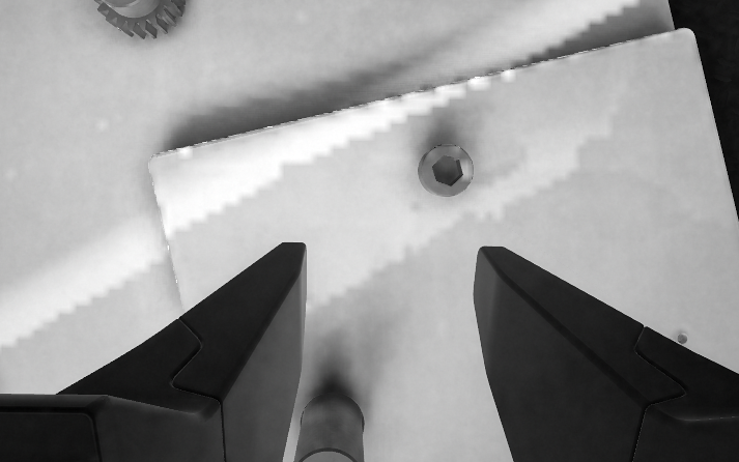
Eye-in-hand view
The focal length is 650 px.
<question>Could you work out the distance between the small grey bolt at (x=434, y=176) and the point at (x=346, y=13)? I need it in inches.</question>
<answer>2.3 inches</answer>
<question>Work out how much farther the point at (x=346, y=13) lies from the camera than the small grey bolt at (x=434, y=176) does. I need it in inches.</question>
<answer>1.0 inches</answer>
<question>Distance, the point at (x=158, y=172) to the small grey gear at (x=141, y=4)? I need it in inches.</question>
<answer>1.7 inches</answer>
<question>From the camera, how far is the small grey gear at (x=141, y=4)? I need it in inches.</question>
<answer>6.4 inches</answer>
